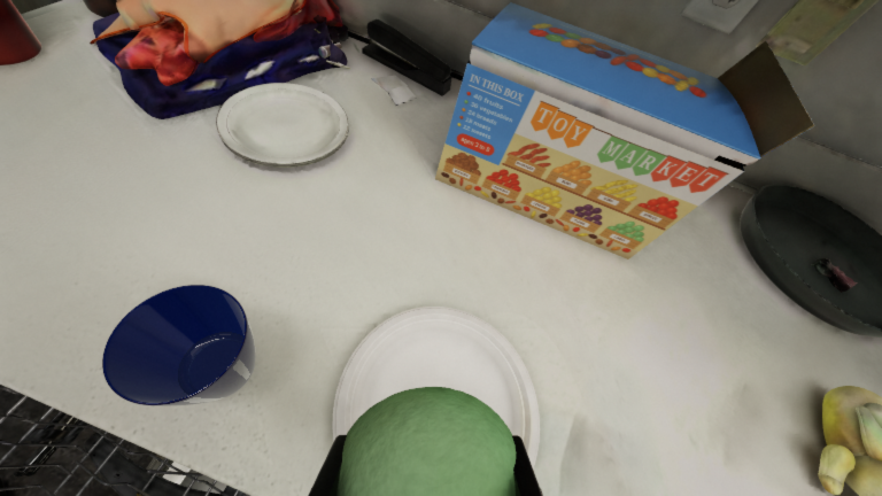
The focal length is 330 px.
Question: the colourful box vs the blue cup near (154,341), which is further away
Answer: colourful box

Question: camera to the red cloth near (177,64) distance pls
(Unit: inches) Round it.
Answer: 16

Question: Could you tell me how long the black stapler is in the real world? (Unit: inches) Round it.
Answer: 6

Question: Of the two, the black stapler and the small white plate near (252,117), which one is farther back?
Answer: black stapler

